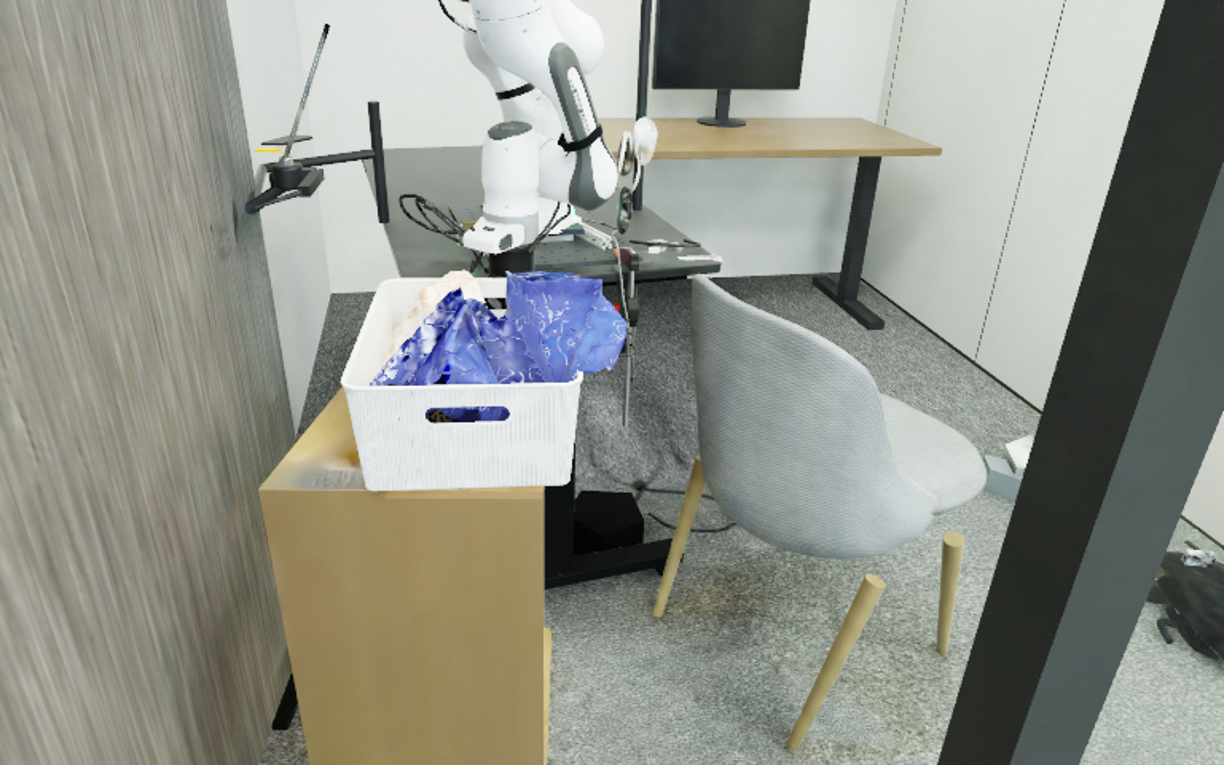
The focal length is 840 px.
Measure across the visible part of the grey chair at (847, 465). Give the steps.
Actual size: about 53.3 cm
Edge pixels: (699, 448), (986, 482)
Size in pixels = sqrt((986 - 699)^2 + (482 - 448)^2) = 289 px
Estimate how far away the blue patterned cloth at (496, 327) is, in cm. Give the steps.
Actual size: about 27.5 cm
Edge pixels: (417, 329), (627, 325)
Size in pixels = sqrt((627 - 417)^2 + (329 - 325)^2) = 210 px
Distance from the camera = focal length * actual size / size in pixels = 840 * 27.5 / 210 = 110.0 cm
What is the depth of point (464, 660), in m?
1.208
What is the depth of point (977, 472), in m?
1.554
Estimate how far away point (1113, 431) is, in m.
0.697
